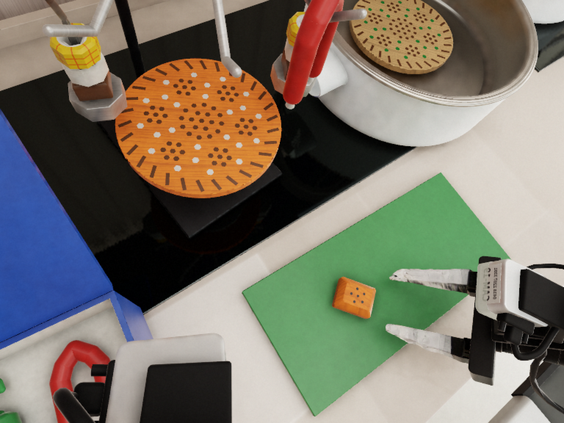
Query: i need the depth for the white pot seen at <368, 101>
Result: The camera is 458 millimeters from the white pot seen at <368, 101>.
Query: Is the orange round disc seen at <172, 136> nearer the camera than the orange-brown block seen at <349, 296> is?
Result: yep
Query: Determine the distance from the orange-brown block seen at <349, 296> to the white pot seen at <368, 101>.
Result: About 244 millimeters, straight-line.
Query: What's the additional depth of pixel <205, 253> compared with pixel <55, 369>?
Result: Looks like 147 millimeters.
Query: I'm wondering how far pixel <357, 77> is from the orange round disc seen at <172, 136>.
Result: I get 236 millimeters.
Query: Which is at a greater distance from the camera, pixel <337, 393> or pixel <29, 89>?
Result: Pixel <29, 89> is further away.
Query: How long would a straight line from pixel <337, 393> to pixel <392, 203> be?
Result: Around 244 millimeters.
